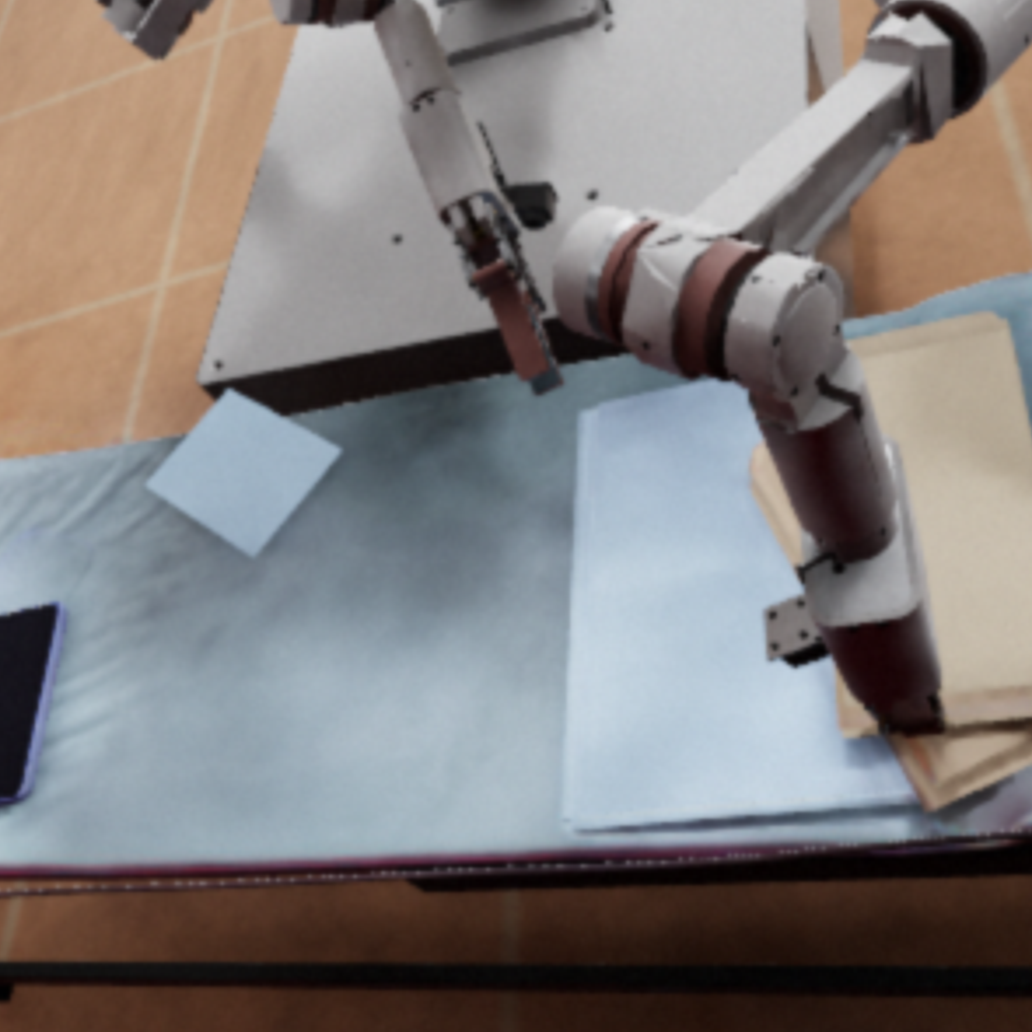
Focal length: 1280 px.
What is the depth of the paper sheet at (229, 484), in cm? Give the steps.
Actual size ≈ 10.3 cm
Endpoints: (199, 521), (283, 420)
Size in pixels = sqrt((283 - 199)^2 + (521 - 420)^2) = 131 px
Depth = focal length * actual size / size in pixels = 1280 * 10.3 / 131 = 100.6 cm
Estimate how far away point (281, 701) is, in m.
0.88
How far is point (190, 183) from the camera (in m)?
2.09
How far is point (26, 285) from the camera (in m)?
2.12
